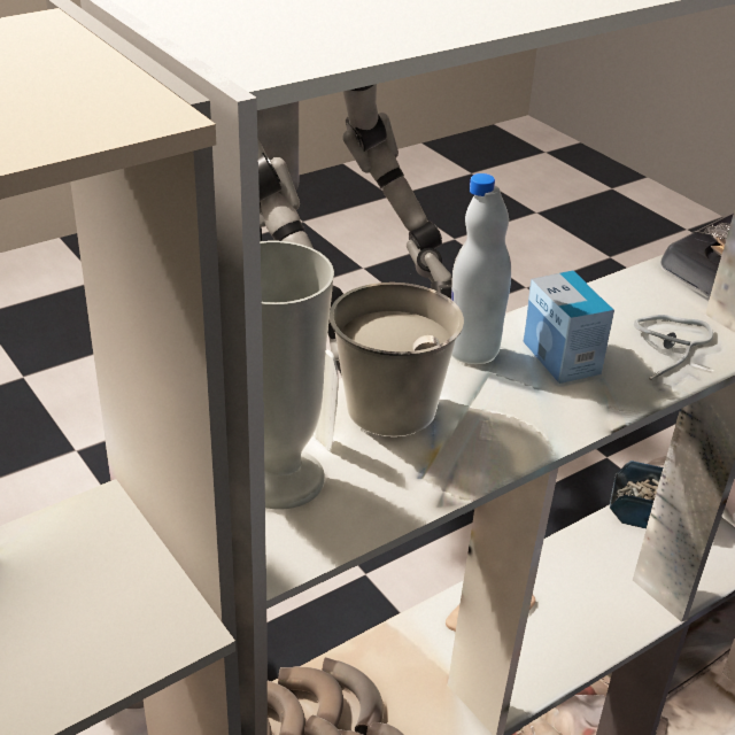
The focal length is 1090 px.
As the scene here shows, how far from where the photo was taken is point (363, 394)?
1.33 metres

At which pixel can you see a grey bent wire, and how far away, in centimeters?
(703, 342), 156.5 centimeters

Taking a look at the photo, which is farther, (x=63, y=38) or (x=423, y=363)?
(x=423, y=363)

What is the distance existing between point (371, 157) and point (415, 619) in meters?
1.12

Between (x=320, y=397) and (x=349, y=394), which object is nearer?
(x=320, y=397)

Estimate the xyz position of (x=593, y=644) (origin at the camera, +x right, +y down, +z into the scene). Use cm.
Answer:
(38.0, 46.7, 182.9)

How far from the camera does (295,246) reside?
1.18 metres

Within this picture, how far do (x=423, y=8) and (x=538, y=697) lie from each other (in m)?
1.16

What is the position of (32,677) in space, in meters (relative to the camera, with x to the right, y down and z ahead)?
(-0.325, 0.301, 1.056)

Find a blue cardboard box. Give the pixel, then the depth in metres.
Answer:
(567, 329), 1.431 metres

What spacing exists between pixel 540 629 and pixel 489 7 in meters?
1.17

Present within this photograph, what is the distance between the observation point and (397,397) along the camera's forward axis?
4.327ft

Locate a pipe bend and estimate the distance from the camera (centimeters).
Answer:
(369,709), 167.2 centimeters

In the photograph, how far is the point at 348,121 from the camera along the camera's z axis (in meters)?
2.47

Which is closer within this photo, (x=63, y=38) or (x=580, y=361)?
(x=63, y=38)

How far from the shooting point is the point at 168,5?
976 mm

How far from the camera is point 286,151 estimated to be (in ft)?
7.69

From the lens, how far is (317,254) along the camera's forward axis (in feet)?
3.84

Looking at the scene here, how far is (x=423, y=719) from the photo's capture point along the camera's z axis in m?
1.70

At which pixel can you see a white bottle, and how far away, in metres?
[484, 225], 1.388 metres

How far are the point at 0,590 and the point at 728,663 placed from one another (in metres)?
1.83
